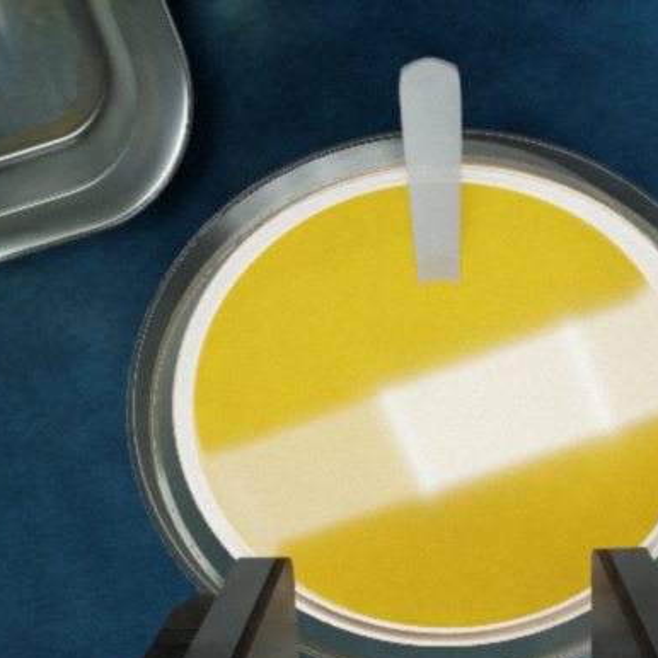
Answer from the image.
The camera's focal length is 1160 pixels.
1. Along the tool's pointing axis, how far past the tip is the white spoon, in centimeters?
6.8 centimetres
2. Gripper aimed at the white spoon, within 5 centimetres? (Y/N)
N
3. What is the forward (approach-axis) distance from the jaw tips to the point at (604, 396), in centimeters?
9.7 centimetres
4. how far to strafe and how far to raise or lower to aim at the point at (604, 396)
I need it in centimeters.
Right: 3.4 centimetres and up: 1.1 centimetres
